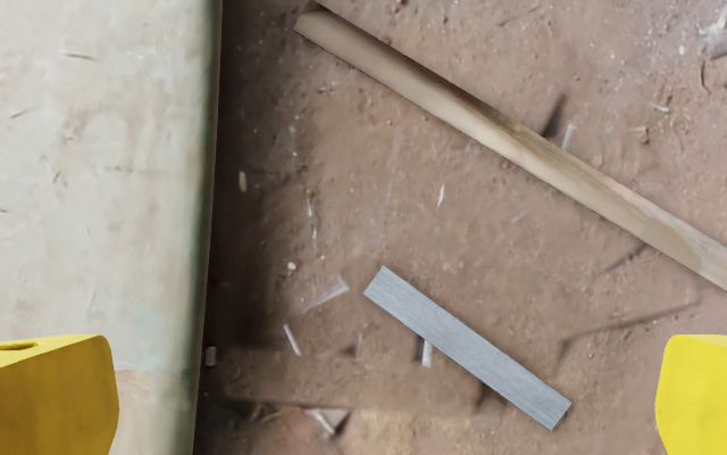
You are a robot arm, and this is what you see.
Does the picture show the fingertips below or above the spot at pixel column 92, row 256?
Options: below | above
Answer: below
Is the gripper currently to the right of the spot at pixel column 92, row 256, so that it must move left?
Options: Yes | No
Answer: Yes
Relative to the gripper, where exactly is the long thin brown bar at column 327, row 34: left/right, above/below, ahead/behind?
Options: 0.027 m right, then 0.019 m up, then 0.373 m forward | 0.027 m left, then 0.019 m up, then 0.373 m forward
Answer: 0.027 m left, then 0.019 m up, then 0.373 m forward
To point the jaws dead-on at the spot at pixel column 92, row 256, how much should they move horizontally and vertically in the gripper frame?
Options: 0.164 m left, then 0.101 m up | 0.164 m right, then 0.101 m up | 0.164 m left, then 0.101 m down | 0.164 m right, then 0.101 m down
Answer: 0.164 m left, then 0.101 m down
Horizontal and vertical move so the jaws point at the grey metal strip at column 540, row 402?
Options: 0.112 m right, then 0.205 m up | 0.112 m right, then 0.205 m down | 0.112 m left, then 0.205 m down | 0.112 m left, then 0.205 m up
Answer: 0.112 m right, then 0.205 m down
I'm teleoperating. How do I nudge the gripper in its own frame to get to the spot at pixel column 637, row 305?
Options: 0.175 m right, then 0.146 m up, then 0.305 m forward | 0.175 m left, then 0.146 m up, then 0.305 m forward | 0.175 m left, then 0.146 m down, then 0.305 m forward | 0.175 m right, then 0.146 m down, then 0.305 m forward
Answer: 0.175 m right, then 0.146 m down, then 0.305 m forward
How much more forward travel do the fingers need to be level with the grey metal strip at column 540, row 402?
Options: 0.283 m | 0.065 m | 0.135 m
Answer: 0.283 m
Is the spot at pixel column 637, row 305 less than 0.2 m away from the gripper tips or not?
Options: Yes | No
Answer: No
